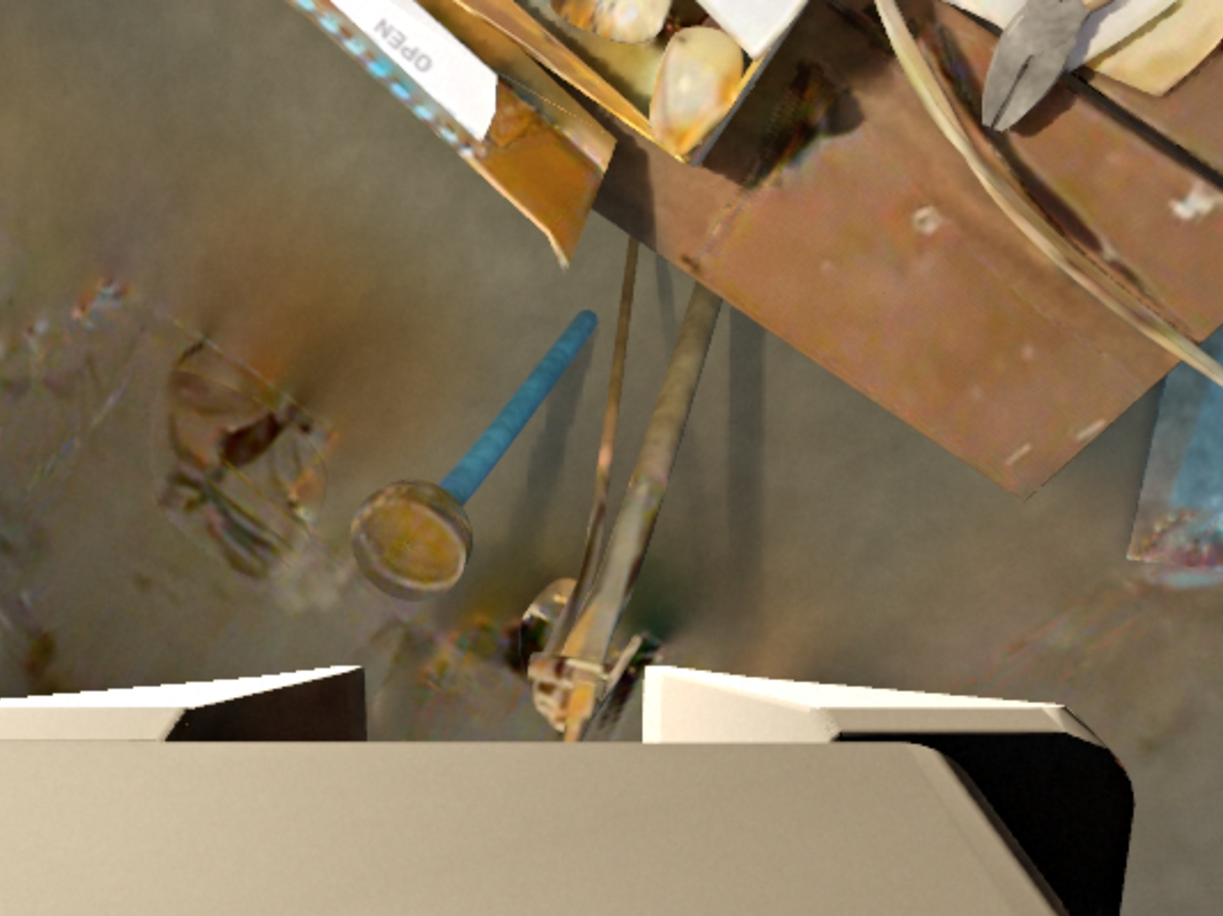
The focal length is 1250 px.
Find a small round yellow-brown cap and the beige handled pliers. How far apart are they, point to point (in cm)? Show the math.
Small round yellow-brown cap: at (404, 538), depth ≈ 96.1 cm
Beige handled pliers: at (1024, 37), depth ≈ 47.0 cm
Offset in the image plane ≈ 35.0 cm
Depth offset = 96.1 − 47.0 = 49.1 cm
Distance = √(offset in the image plane² + depth offset²) = √(35.0² + 49.1²) = 60.3 cm
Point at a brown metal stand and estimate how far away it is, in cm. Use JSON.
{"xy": [572, 692], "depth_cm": 75.6}
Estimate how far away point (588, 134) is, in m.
0.521
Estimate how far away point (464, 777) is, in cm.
7.6
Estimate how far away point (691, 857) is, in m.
0.069
